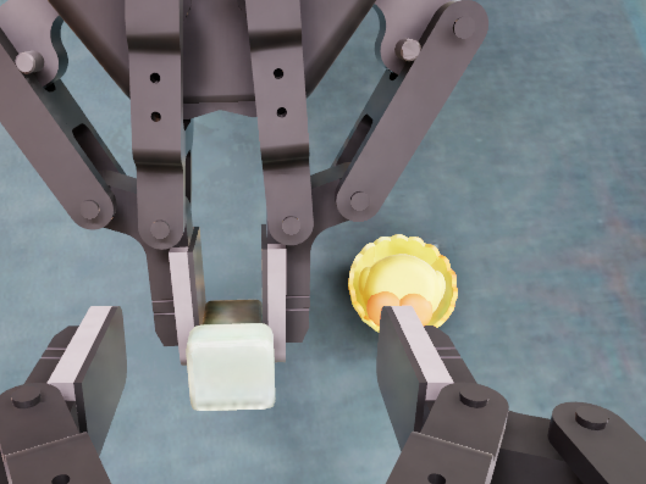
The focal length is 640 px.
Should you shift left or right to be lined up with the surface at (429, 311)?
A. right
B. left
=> A. right
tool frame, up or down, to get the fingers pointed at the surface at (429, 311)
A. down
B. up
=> A. down
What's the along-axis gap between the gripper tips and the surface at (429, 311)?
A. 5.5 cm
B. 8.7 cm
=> B. 8.7 cm
